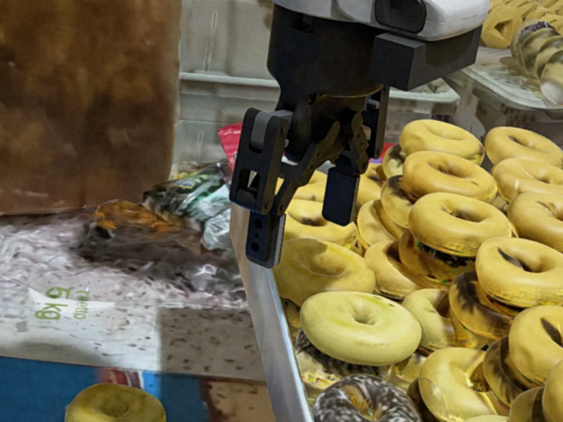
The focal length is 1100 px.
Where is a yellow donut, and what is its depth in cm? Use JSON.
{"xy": [377, 338], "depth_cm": 71.2}
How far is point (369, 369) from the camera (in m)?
0.730
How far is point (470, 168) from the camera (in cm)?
88.3
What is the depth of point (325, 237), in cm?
85.1
